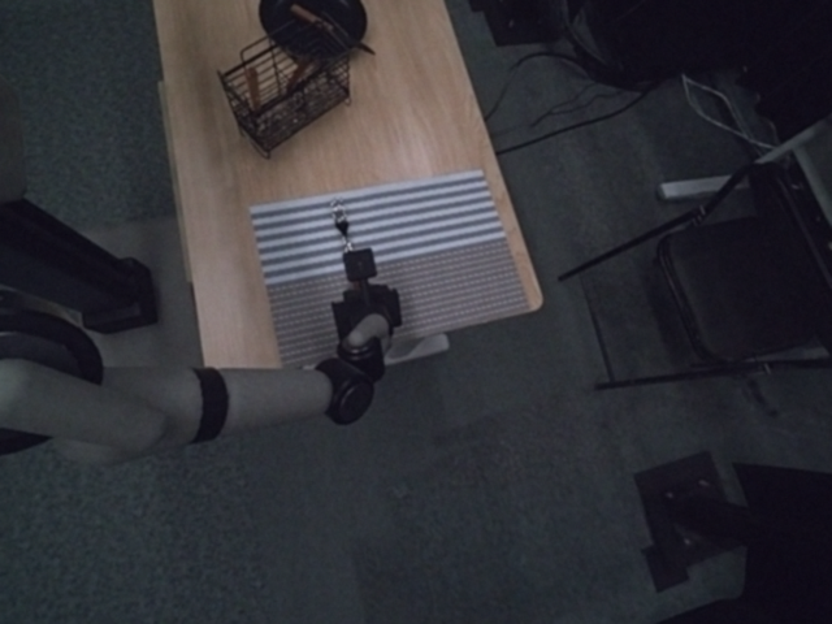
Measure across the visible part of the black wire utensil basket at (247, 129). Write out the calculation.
Physical size ≈ 23.5 cm
Opposite edges: (235, 117), (348, 43)
Apparent size = √((348 - 235)² + (117 - 43)²) = 135 px
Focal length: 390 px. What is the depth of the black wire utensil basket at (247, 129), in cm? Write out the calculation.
Distance from the camera = focal length · physical size / apparent size = 390 · 23.5 / 135 = 67.9 cm
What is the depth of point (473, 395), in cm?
127.8
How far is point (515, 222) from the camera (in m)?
0.770
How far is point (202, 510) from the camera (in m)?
1.081
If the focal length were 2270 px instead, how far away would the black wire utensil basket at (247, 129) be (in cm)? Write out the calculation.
Distance from the camera = focal length · physical size / apparent size = 2270 · 23.5 / 135 = 395.1 cm
